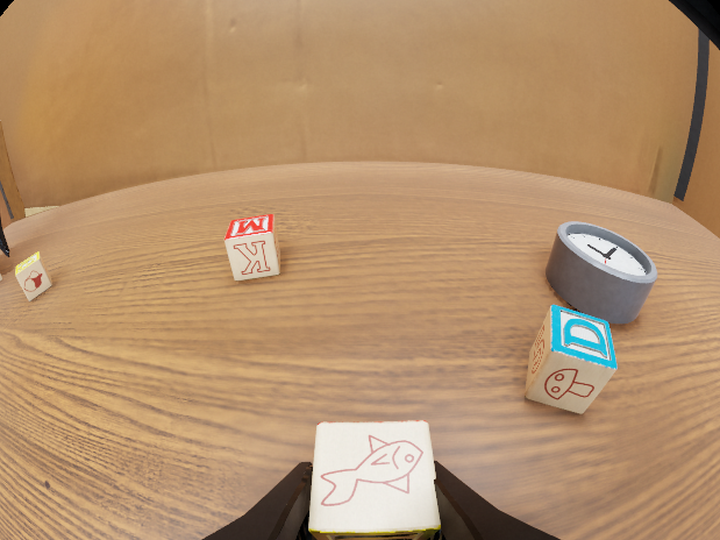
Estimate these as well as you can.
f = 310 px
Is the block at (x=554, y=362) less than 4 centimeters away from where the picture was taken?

nope

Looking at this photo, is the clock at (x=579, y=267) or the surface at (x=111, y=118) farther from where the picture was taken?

the surface at (x=111, y=118)

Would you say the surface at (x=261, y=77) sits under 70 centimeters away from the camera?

yep

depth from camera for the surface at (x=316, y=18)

33.2 centimeters

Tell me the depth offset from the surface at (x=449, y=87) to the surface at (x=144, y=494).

-31.2 centimeters

